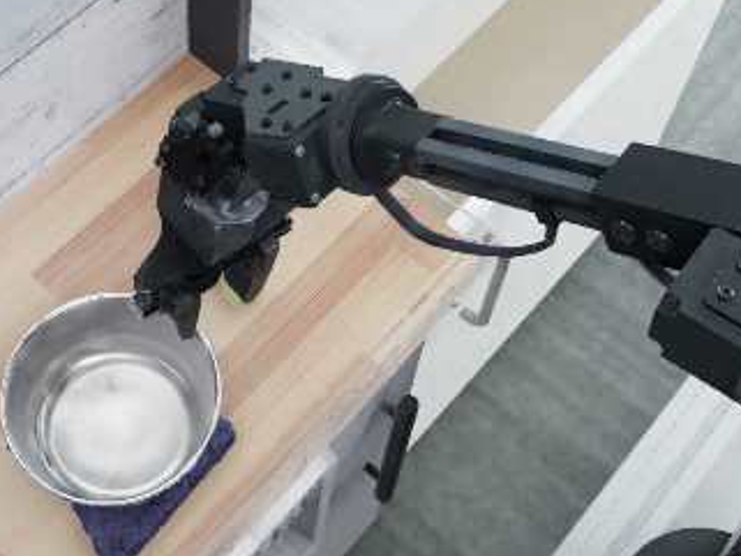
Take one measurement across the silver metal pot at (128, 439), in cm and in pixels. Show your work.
True size ≈ 11.7 cm
Opposite edges: (14, 352), (205, 451)
Apparent size = √((205 − 14)² + (451 − 352)²) = 215 px
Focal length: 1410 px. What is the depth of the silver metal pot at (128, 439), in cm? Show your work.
Distance = focal length × true size ÷ apparent size = 1410 × 11.7 ÷ 215 = 76.7 cm
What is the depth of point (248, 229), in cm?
70.0
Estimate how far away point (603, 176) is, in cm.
47.9
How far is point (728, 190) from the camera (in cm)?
45.1
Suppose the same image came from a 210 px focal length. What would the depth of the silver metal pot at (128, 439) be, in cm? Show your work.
Distance = focal length × true size ÷ apparent size = 210 × 11.7 ÷ 215 = 11.4 cm
